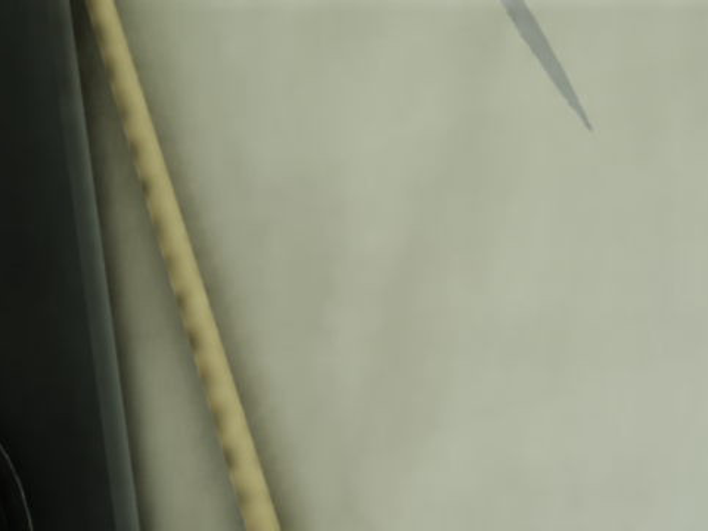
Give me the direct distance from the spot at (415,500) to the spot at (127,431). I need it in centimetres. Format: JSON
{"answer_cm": 4.9}
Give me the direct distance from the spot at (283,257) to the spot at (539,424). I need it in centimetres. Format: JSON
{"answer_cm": 5.0}
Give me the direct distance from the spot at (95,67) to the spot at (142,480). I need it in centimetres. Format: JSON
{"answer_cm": 7.0}
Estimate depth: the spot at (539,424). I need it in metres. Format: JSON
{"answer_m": 0.170}
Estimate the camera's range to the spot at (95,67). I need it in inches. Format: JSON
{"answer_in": 7.1}
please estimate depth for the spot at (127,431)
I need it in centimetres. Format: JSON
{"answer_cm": 17.6}
